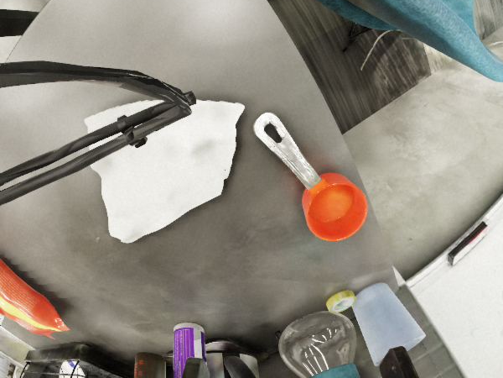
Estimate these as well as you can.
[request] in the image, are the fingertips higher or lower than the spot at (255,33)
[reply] lower
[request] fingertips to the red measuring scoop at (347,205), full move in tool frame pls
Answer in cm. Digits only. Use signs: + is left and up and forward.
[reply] [-6.1, 1.4, 13.4]
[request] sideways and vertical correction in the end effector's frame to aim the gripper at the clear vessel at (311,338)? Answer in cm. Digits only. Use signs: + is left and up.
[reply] [-4.8, -20.5]
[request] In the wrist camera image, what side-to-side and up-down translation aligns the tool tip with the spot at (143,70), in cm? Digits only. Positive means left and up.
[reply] [10.2, 13.4]
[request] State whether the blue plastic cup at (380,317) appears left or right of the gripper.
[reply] right
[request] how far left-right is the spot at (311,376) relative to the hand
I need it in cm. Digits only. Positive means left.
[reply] -4.8
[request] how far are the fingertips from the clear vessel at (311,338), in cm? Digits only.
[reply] 25.0
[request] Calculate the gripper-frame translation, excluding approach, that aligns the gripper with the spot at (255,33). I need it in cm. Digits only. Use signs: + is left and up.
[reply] [2.3, 15.7]
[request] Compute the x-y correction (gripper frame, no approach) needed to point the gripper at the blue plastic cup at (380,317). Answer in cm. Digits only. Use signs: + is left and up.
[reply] [-14.9, -17.5]
